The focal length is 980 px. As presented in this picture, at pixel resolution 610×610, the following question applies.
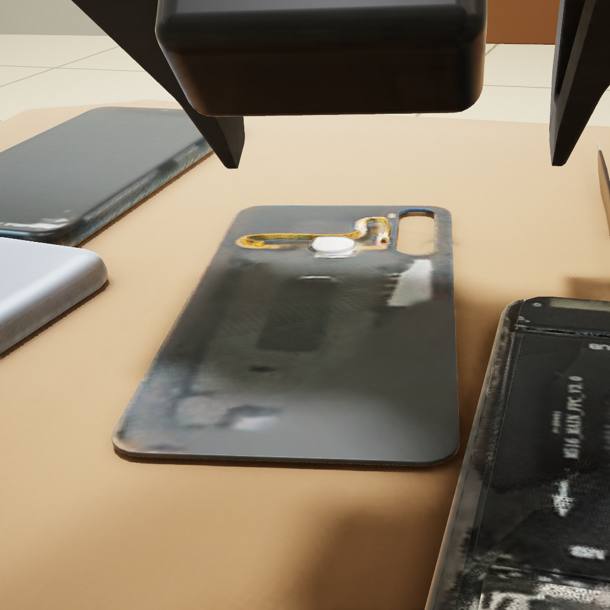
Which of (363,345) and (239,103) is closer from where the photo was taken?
(239,103)

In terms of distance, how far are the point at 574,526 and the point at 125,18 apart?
13.8 cm

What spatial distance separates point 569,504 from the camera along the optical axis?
0.555 ft

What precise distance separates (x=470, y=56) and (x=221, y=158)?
5.82 inches

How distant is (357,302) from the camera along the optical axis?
0.262 metres

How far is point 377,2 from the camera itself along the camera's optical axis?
119 mm

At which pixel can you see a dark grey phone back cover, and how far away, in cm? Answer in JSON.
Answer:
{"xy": [296, 342], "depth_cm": 24.2}

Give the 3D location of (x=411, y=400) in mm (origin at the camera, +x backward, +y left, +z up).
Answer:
(-214, -23, -21)

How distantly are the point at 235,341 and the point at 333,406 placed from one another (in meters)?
0.041

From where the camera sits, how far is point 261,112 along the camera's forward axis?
0.453 ft

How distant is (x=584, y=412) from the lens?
0.196 metres

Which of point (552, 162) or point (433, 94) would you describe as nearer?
point (433, 94)

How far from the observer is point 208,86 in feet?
0.432

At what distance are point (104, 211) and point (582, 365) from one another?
0.582ft

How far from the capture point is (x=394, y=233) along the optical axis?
1.012 ft

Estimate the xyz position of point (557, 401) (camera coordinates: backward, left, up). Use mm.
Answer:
(-201, -52, -20)

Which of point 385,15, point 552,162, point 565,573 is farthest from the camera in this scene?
point 552,162

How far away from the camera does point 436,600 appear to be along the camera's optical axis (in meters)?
0.147
